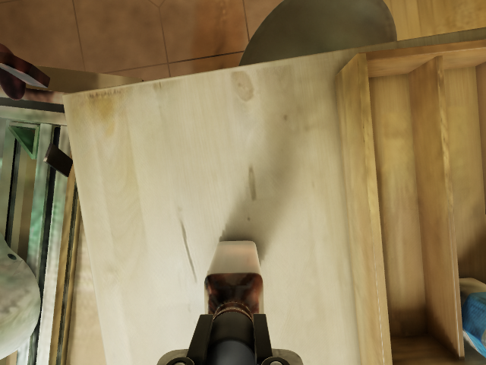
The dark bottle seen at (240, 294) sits 2.2 centimeters from the gripper's fingertips.
